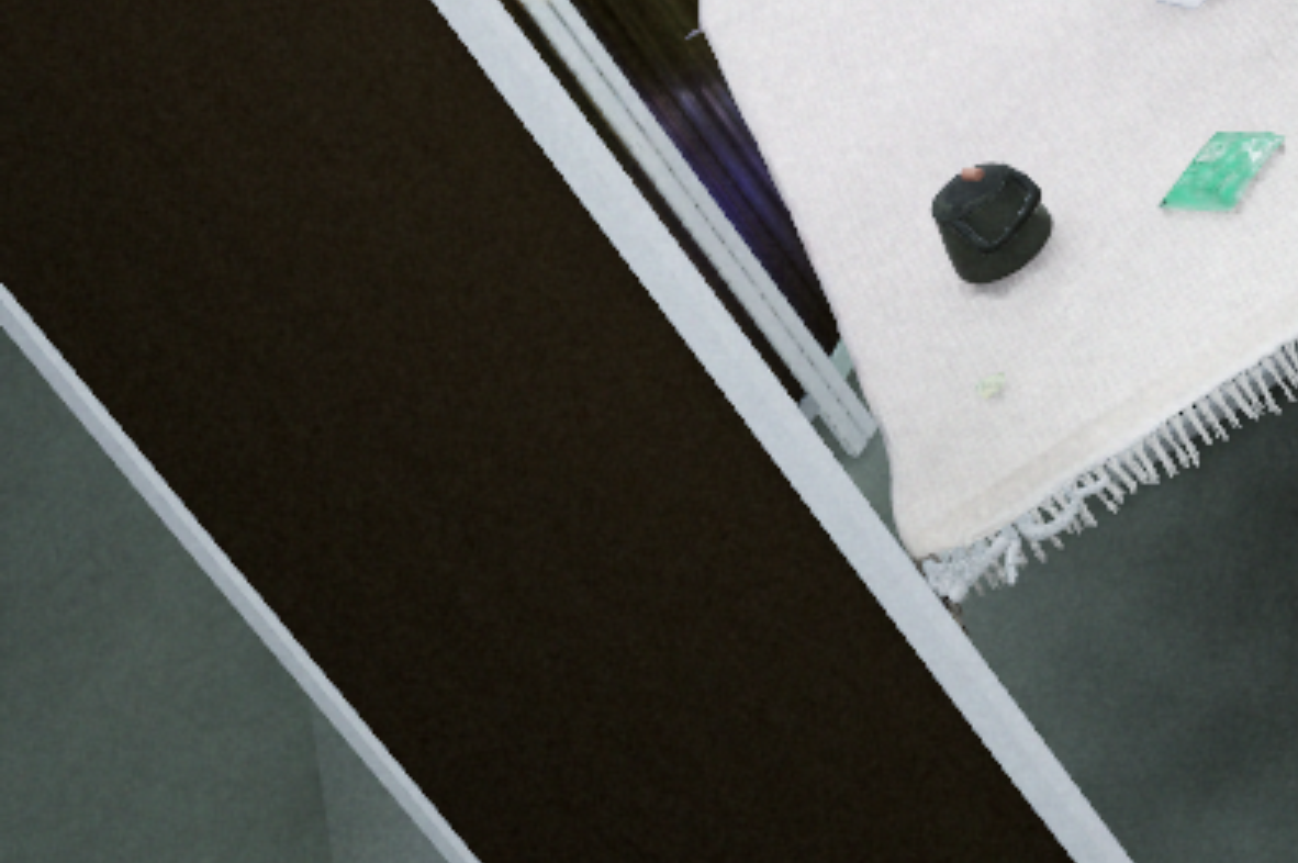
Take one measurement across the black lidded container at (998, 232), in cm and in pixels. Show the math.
Actual span ≈ 6.4 cm
Edge pixels: (978, 208), (1026, 266)
Apparent span = √((1026 - 978)² + (266 - 208)²) = 75 px
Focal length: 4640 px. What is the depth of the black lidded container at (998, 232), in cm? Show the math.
Distance = focal length × actual span / apparent span = 4640 × 6.4 / 75 = 395.9 cm
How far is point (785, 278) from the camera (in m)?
5.232
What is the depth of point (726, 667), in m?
3.402
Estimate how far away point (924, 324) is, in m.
3.882
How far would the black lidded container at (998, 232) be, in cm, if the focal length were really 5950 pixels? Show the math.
Distance = focal length × actual span / apparent span = 5950 × 6.4 / 75 = 507.7 cm
